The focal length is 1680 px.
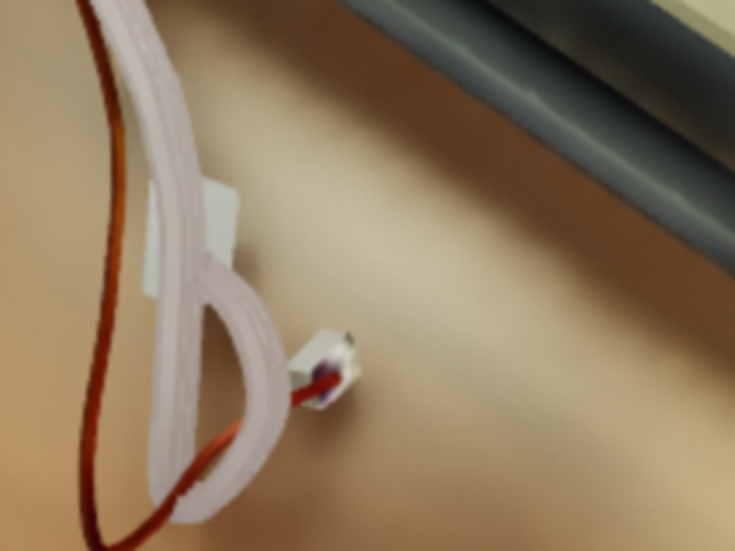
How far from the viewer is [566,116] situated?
151mm

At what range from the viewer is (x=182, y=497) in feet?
0.505

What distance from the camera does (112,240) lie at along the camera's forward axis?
15.6 cm

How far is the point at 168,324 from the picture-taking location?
6.37 inches

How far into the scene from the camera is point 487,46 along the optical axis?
0.153m

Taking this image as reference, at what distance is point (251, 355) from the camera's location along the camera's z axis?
0.155m

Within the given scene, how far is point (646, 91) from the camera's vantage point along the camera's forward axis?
6.66 inches

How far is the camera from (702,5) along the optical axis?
179mm
